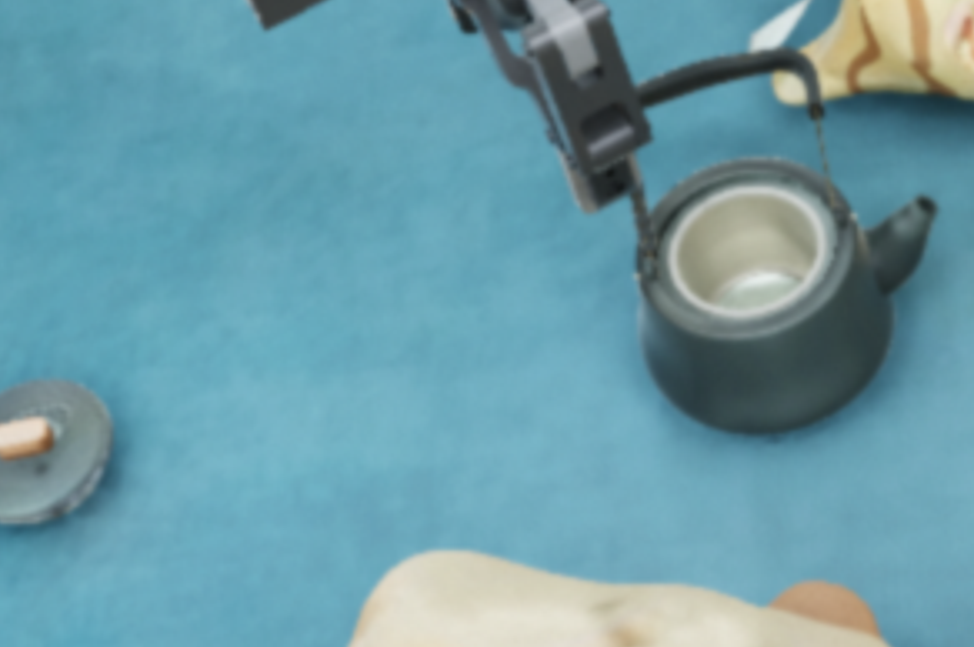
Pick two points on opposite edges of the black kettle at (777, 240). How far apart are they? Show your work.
True size ~ 10.5 cm
Edge pixels: (637, 248), (930, 233)
Size in the image = sqrt((930 - 637)**2 + (248 - 233)**2) = 293 px
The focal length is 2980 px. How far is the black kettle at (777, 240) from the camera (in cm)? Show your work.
Depth = focal length * true size / size in the image = 2980 * 10.5 / 293 = 106.8 cm
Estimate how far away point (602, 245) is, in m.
1.15
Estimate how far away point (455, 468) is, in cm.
109.8
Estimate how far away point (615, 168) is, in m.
0.93
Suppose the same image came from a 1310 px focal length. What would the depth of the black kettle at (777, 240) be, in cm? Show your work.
Depth = focal length * true size / size in the image = 1310 * 10.5 / 293 = 46.9 cm
